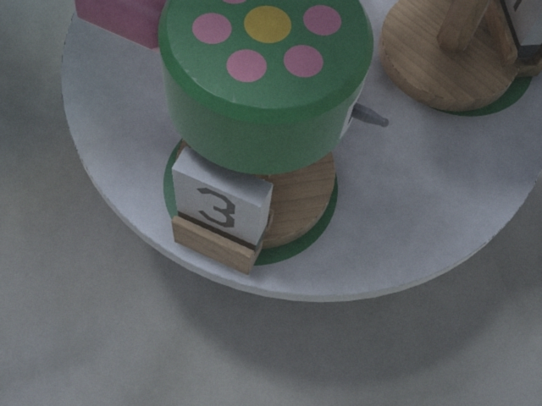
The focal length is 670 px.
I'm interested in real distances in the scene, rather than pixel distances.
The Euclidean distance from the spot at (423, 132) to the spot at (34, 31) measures twenty-one centimetres.
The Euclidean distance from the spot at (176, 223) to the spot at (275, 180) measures four centimetres.
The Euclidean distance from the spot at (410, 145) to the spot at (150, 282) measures thirteen centimetres.
